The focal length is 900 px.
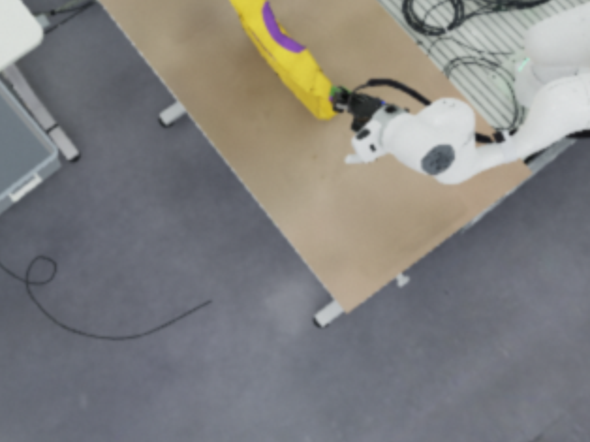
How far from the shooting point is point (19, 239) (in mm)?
3206

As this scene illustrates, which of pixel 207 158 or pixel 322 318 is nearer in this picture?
pixel 322 318

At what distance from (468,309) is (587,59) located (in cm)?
127.1

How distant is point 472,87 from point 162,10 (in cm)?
89.0

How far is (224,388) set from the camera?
3067mm

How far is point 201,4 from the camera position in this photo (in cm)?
246.2

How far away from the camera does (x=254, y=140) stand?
2.353m

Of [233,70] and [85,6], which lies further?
[85,6]

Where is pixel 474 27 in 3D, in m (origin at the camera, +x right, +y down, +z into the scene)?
(0.511, -0.553, 2.586)

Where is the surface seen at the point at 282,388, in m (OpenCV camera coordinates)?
(-0.042, 0.569, 3.068)

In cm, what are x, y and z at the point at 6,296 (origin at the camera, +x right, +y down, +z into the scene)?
(-102.7, 26.8, 314.9)

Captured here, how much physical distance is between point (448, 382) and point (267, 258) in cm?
74.8

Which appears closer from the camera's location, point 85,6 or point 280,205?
point 280,205

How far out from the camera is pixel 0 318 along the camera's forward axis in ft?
10.260

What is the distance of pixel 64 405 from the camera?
3047 mm

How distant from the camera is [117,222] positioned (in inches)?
127.00

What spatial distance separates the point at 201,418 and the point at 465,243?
1.101 metres

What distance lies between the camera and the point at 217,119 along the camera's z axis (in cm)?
236.9

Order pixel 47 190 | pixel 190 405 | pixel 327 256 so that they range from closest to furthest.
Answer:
pixel 327 256 → pixel 190 405 → pixel 47 190

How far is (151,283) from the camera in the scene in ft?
10.386

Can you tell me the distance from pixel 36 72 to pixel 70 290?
0.872 m

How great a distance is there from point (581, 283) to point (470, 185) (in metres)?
1.059

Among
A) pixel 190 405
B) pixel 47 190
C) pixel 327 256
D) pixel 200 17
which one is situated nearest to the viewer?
pixel 327 256
